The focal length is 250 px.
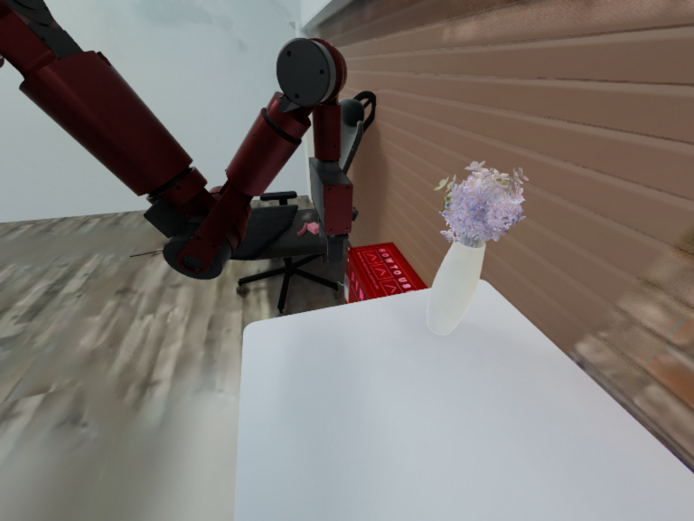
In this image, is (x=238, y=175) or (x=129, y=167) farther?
(x=238, y=175)

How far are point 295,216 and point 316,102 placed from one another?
1.363m

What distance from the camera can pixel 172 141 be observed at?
0.320 meters

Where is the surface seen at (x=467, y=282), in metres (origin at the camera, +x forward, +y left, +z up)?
(0.425, -0.204, -0.037)

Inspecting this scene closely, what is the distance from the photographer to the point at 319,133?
1.214 feet

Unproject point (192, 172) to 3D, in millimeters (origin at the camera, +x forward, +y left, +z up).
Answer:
(343, 210, 120)

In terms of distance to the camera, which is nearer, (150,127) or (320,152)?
(150,127)

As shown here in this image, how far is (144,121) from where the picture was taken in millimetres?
290

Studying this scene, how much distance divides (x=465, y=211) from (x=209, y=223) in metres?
0.343

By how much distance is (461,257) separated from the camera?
411mm

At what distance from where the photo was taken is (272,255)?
1329mm

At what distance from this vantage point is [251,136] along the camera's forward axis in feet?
1.115

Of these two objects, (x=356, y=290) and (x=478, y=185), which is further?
(x=356, y=290)

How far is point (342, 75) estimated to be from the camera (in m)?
0.301

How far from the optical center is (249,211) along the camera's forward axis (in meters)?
0.450

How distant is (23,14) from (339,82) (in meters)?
0.292

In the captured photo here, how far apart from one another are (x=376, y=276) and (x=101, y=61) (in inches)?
34.61
